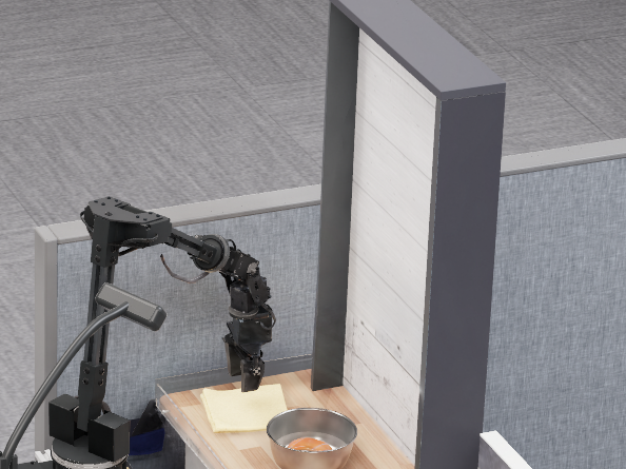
From the viewpoint of this photo, the point at <26, 370> is five hundred eighty centimetres away.
The metal bowl near <331, 424> is at a depth of four hundred thirty-eight centimetres.
In camera coordinates, the point at <302, 408> has a depth of four hundred thirty-seven centimetres.
The camera's distance to the point at <31, 465> comes out to four hundred twenty-one centimetres.
The point at <89, 208> lies at roughly four hundred thirteen centimetres from the camera.
By my estimate, the point at <84, 357> is four hundred fifteen centimetres from the camera.
